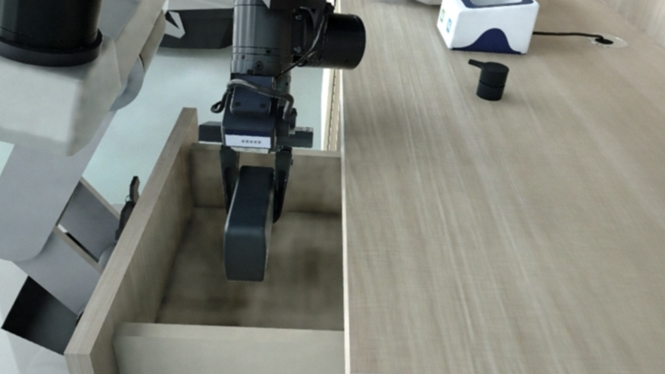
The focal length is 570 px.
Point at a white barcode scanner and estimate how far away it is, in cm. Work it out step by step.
Pixel: (510, 6)
Endpoints: (439, 14), (535, 20)
Apparent span = √((535 - 439)² + (20 - 14)²) = 96 px
Real span ≈ 13.6 cm
Distance from the camera = focal length × real span / apparent span = 570 × 13.6 / 96 = 80.8 cm
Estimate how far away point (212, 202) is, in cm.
65.1
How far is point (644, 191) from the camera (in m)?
0.512
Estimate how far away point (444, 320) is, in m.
0.363
